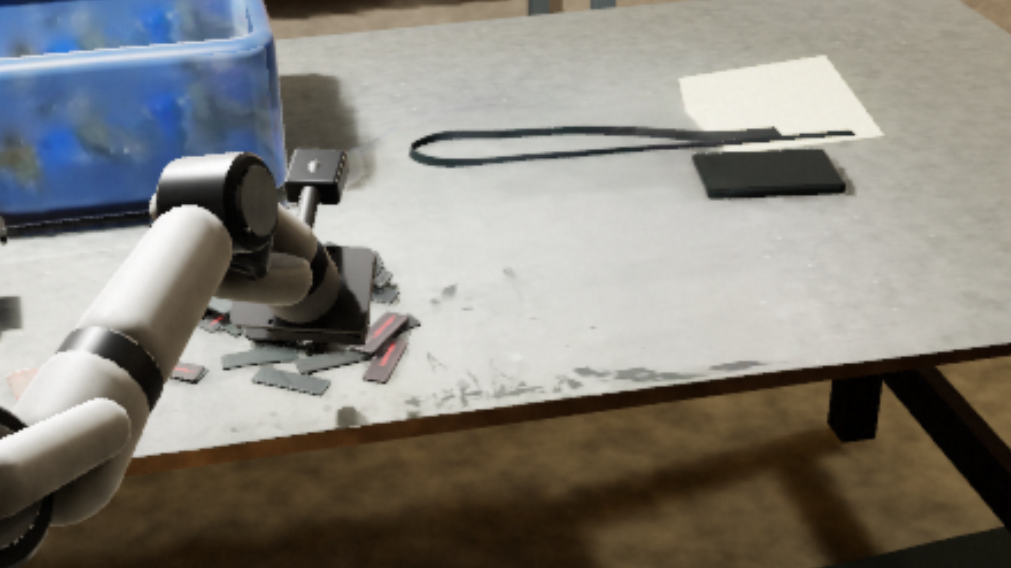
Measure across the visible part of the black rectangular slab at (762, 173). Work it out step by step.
Actual size ≈ 14.3 cm
Edges: (696, 176), (838, 170)
Apparent size = √((838 − 696)² + (176 − 170)²) = 142 px
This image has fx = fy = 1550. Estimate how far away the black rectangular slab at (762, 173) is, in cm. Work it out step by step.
Depth = focal length × actual size / apparent size = 1550 × 14.3 / 142 = 156.1 cm
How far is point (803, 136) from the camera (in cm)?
166.6
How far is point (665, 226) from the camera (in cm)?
150.2
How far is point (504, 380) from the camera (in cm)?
127.3
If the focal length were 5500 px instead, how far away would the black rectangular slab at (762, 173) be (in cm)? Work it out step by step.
Depth = focal length × actual size / apparent size = 5500 × 14.3 / 142 = 553.9 cm
